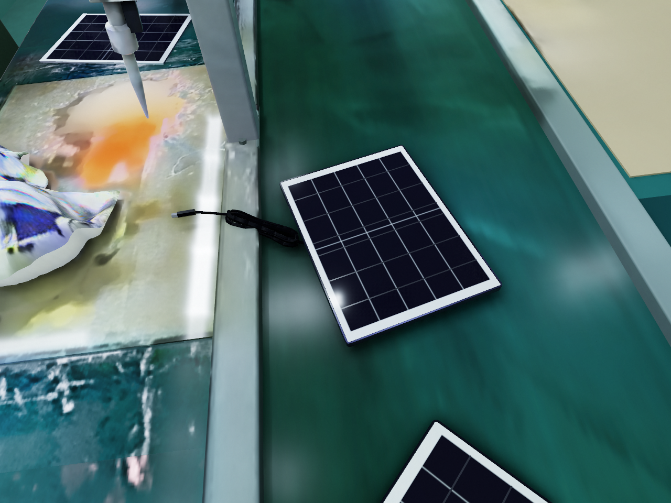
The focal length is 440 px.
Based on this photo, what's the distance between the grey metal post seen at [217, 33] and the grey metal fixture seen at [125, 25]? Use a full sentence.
The segment joining the grey metal post seen at [217, 33] and the grey metal fixture seen at [125, 25] has a length of 102 mm.
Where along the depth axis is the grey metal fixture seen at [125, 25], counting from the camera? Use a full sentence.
From the lens, the grey metal fixture seen at [125, 25] is about 441 mm away.
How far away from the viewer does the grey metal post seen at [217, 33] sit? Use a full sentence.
Relative to the camera, the grey metal post seen at [217, 33] sits at a depth of 422 mm.
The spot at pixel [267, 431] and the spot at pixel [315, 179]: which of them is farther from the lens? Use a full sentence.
Ranking the spot at pixel [267, 431] and the spot at pixel [315, 179] by depth, the farther comes out as the spot at pixel [315, 179].
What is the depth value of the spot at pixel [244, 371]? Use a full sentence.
The camera sees the spot at pixel [244, 371] at a depth of 362 mm.
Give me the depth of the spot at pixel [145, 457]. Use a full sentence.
Seen from the camera, the spot at pixel [145, 457] lies at a depth of 335 mm.
